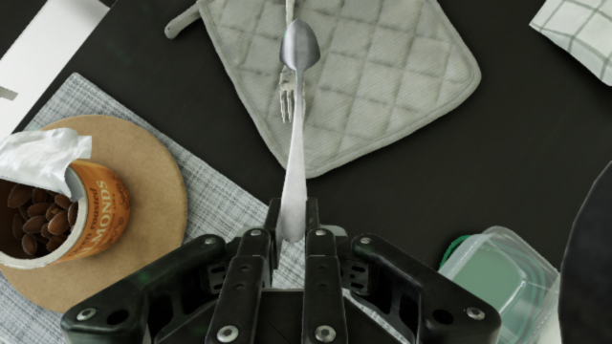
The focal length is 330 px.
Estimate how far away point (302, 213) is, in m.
0.172
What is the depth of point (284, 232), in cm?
16.7
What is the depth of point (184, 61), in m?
0.329
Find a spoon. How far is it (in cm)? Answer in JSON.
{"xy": [298, 57], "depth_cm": 22.9}
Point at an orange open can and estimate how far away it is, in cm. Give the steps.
Location: (100, 197)
Endpoints: (65, 128), (65, 260)
Span in the image = 260 - 128 = 132 px
Physical span ≈ 10.0 cm
Distance from the camera = focal length × physical span / span in the image = 330 × 10.0 / 132 = 25.0 cm
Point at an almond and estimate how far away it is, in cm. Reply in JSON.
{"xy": [35, 212], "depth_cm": 26.4}
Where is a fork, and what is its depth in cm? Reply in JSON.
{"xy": [291, 75], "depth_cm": 31.0}
